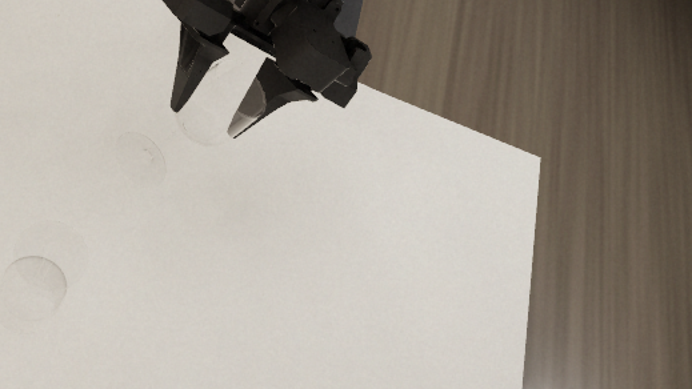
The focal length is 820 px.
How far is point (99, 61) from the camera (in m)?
0.841
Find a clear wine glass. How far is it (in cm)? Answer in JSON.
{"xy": [206, 113], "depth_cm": 64.7}
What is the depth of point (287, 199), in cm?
85.6
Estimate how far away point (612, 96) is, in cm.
227.8
